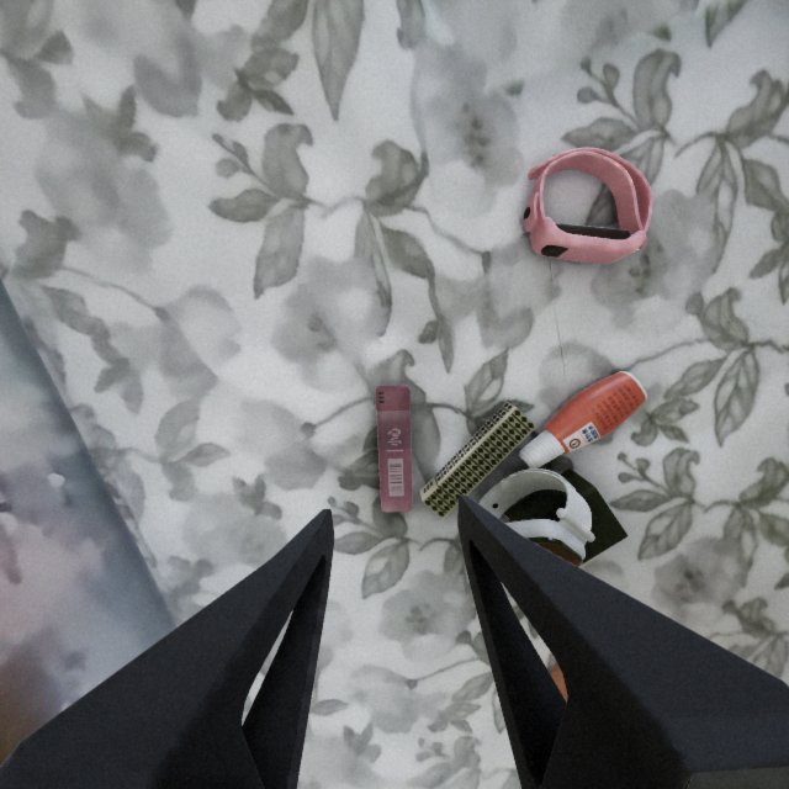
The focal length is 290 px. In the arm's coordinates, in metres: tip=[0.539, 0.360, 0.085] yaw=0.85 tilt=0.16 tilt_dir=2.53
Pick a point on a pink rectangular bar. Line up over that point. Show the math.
Pink rectangular bar: pixel (398, 454)
Where the gripper would land: (394, 449)
Offset right in the image ≈ 0.002 m
Offset up in the image ≈ -0.002 m
Image right, in the arm's axes = (cos(yaw), sin(yaw)) = (cos(0.85), sin(0.85)) = (0.660, 0.751)
Image up, in the arm's axes = (-sin(yaw), cos(yaw)) = (-0.751, 0.660)
Move = offset right * image right + offset up * image up = 0.002 * (0.660, 0.751) + (-0.002) * (-0.751, 0.660) = (0.003, 0.000) m
New position = tip + move = (0.539, 0.360) + (0.003, 0.000) = (0.542, 0.360) m
Length of the move = sqrt(0.003^2 + 0.000^2) = 0.003 m
Lined up to begin with (within 0.02 m)? 0.003 < 0.02, so yes
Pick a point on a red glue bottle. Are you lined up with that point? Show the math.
Red glue bottle: pixel (612, 391)
Where the gripper would land: (394, 449)
Offset right in the image ≈ 0.123 m
Offset up in the image ≈ 0.032 m
Image right, in the arm's axes = (cos(yaw), sin(yaw)) = (cos(0.85), sin(0.85)) = (0.660, 0.751)
Image up, in the arm's axes = (-sin(yaw), cos(yaw)) = (-0.751, 0.660)
Move = offset right * image right + offset up * image up = 0.123 * (0.660, 0.751) + 0.032 * (-0.751, 0.660) = (0.057, 0.113) m
New position = tip + move = (0.539, 0.360) + (0.057, 0.113) = (0.596, 0.473) m
Length of the move = sqrt(0.057^2 + 0.113^2) = 0.127 m
Lined up (within 0.02 m)? 0.127 >= 0.02, so no
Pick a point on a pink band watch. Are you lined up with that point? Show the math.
Pink band watch: pixel (598, 165)
Where the gripper would land: (394, 449)
Offset right in the image ≈ 0.109 m
Offset up in the image ≈ 0.148 m
Image right, in the arm's axes = (cos(yaw), sin(yaw)) = (cos(0.85), sin(0.85)) = (0.660, 0.751)
Image up, in the arm's axes = (-sin(yaw), cos(yaw)) = (-0.751, 0.660)
Move = offset right * image right + offset up * image up = 0.109 * (0.660, 0.751) + 0.148 * (-0.751, 0.660) = (-0.039, 0.180) m
New position = tip + move = (0.539, 0.360) + (-0.039, 0.180) = (0.500, 0.540) m
Length of the move = sqrt((-0.039)^2 + 0.180^2) = 0.184 m
Lined up (within 0.02 m)? 0.184 >= 0.02, so no
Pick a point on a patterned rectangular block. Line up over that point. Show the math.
Patterned rectangular block: pixel (515, 425)
Where the gripper would land: (394, 449)
Offset right in the image ≈ 0.070 m
Offset up in the image ≈ 0.013 m
Image right, in the arm's axes = (cos(yaw), sin(yaw)) = (cos(0.85), sin(0.85)) = (0.660, 0.751)
Image up, in the arm's axes = (-sin(yaw), cos(yaw)) = (-0.751, 0.660)
Move = offset right * image right + offset up * image up = 0.070 * (0.660, 0.751) + 0.013 * (-0.751, 0.660) = (0.036, 0.061) m
New position = tip + move = (0.539, 0.360) + (0.036, 0.061) = (0.575, 0.421) m
Length of the move = sqrt(0.036^2 + 0.061^2) = 0.071 m
Lined up to begin with (within 0.02 m)? 0.071 >= 0.02, so no
